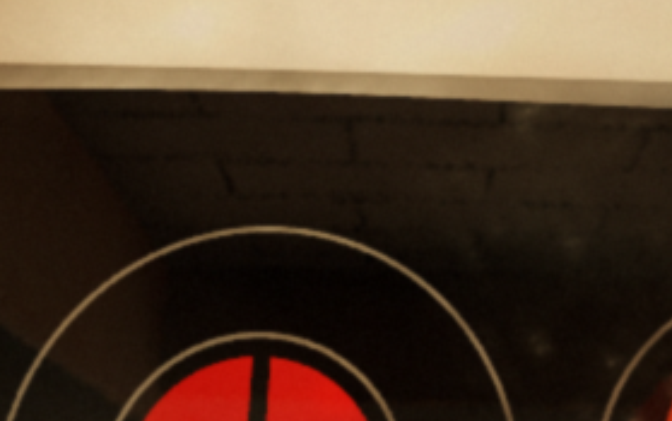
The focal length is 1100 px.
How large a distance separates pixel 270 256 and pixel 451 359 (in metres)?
0.045

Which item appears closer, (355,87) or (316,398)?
(316,398)

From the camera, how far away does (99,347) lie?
0.233 meters

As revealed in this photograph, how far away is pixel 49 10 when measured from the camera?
26.6 cm

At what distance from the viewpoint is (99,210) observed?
0.798 ft

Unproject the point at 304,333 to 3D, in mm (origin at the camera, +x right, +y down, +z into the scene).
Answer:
(-7, 26, 231)

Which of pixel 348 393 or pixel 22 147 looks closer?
pixel 348 393

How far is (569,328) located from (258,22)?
0.102 m

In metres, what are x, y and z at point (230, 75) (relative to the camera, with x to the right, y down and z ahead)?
(-0.024, -0.030, 0.252)

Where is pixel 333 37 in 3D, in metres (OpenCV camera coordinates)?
(0.000, -0.040, 0.259)

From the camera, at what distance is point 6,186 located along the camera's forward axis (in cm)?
24.7

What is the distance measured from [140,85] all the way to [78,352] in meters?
0.062

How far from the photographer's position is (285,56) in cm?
25.8

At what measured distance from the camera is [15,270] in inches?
9.44

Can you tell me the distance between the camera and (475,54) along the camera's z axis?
0.837 feet

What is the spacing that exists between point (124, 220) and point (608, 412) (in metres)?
0.111

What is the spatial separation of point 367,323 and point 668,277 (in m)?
0.065

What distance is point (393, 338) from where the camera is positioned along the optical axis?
0.752 feet

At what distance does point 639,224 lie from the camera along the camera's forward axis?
0.768ft

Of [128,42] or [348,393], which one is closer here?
[348,393]

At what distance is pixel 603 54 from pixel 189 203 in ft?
0.330
